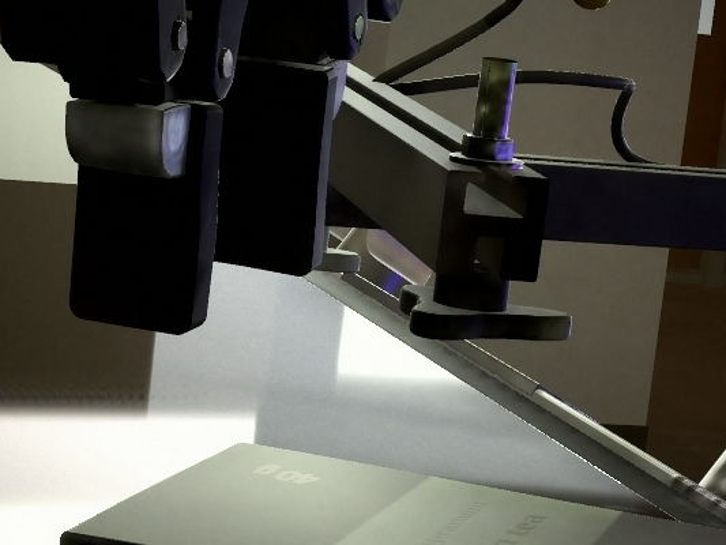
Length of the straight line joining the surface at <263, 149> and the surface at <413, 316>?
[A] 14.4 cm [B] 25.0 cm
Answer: [A] 14.4 cm
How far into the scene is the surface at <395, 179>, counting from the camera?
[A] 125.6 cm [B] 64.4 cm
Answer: [B] 64.4 cm
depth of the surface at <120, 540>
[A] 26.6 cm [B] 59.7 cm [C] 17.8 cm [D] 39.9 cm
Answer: [D] 39.9 cm
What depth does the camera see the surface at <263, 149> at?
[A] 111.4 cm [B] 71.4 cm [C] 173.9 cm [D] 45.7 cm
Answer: [D] 45.7 cm
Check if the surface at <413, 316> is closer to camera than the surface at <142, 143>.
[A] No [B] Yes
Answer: [A] No
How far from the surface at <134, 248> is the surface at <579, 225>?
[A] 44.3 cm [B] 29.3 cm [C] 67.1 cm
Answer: [A] 44.3 cm
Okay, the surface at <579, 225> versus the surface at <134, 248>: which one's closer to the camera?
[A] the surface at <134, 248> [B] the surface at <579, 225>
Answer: [A] the surface at <134, 248>
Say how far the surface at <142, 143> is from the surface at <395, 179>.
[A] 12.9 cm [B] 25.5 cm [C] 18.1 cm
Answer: [B] 25.5 cm
